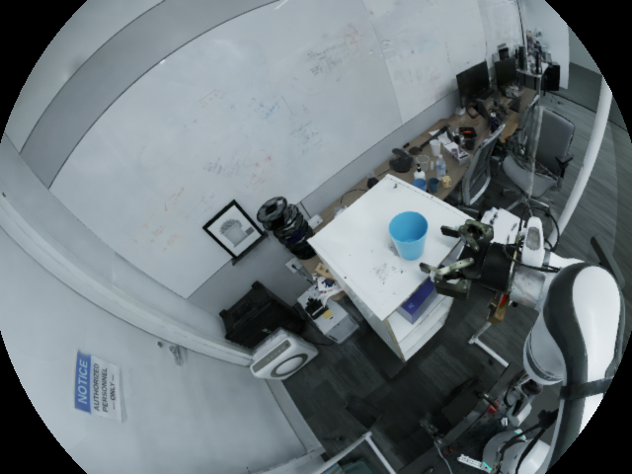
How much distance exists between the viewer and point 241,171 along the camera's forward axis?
1.21m

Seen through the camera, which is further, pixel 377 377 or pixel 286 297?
pixel 286 297

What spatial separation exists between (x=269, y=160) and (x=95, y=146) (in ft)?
3.28

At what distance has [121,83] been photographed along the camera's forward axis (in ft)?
1.97

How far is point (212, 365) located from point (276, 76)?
1.87 metres

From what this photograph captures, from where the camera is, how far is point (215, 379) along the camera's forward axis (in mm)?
1207

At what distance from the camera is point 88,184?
0.72 m

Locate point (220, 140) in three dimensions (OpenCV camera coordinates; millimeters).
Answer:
(-502, -507, 1050)

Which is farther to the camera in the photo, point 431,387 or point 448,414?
point 431,387

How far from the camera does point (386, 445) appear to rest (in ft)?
3.52

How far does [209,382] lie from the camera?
1134 mm

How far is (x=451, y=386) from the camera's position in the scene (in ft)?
3.81

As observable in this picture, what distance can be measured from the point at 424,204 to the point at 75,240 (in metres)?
1.50

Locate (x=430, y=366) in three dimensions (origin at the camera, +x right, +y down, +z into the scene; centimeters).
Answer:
(83.4, 94.9, 132.6)

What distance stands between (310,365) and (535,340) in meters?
1.85

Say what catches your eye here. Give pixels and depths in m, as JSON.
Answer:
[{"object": "blue cup", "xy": [401, 232], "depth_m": 0.458}, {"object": "hard case", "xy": [238, 323], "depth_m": 1.483}, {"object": "grey office chair", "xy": [533, 171], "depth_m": 1.274}, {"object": "air purifier", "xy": [270, 354], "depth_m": 1.409}]

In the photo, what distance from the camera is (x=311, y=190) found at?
1534 millimetres

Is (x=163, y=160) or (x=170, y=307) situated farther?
(x=170, y=307)
